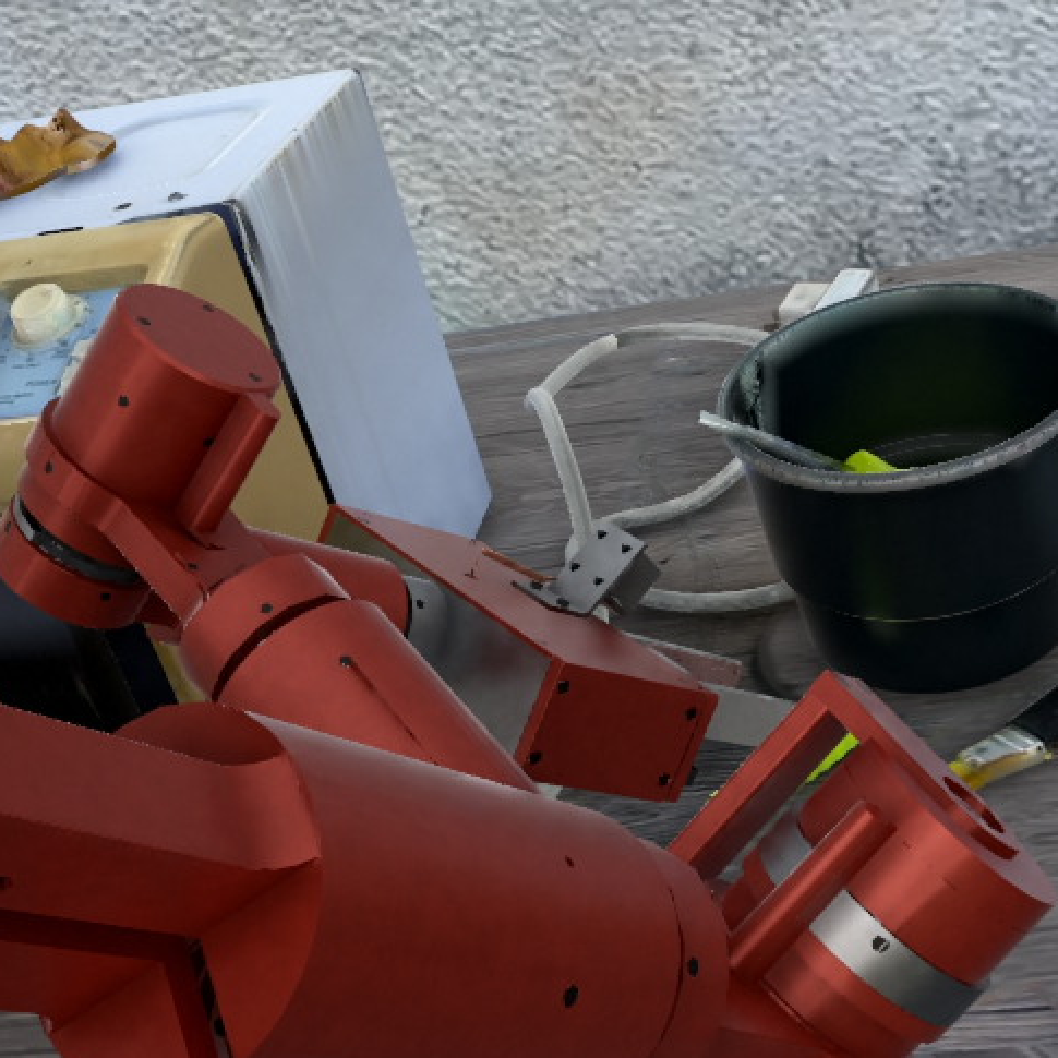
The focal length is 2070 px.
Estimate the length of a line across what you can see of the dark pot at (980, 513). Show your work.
Physical span ~ 19.1 cm
Edge pixels: (911, 286), (911, 693)
Span in pixels = 693 - 286 = 407 px
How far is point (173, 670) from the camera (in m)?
0.807
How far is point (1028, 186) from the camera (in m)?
1.772
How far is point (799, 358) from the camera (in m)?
0.955
